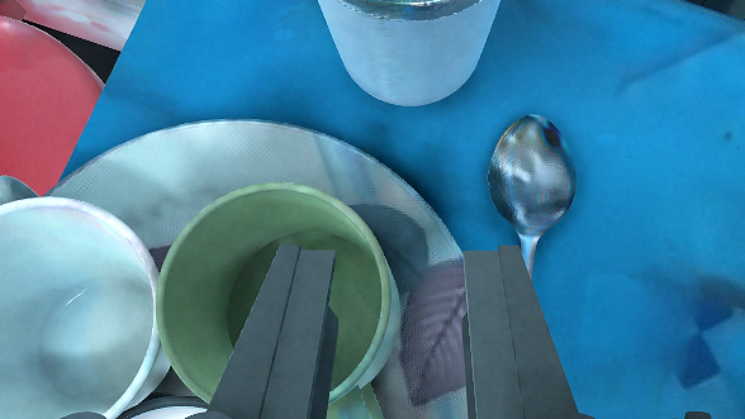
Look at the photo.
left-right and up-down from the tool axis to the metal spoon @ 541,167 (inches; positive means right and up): (+2.4, -2.8)
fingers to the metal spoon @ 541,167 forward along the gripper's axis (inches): 8.2
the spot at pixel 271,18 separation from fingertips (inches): 10.6
